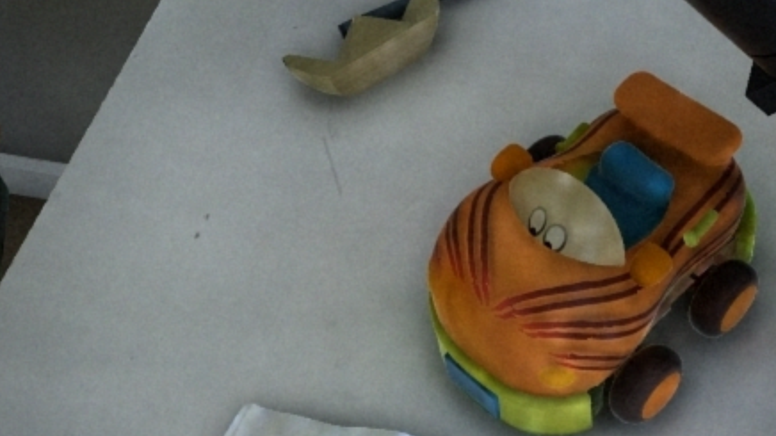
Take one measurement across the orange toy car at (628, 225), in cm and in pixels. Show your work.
Actual size ≈ 12.6 cm
Edge pixels: (473, 401), (724, 118)
Apparent size = √((724 − 473)² + (401 − 118)²) = 378 px
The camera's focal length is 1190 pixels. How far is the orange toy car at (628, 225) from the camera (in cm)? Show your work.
Distance = focal length × actual size ÷ apparent size = 1190 × 12.6 ÷ 378 = 39.7 cm
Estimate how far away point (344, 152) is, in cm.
49.0
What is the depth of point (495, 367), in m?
0.389
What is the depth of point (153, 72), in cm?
53.1
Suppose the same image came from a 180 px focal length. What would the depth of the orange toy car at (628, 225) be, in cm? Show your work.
Distance = focal length × actual size ÷ apparent size = 180 × 12.6 ÷ 378 = 6.0 cm
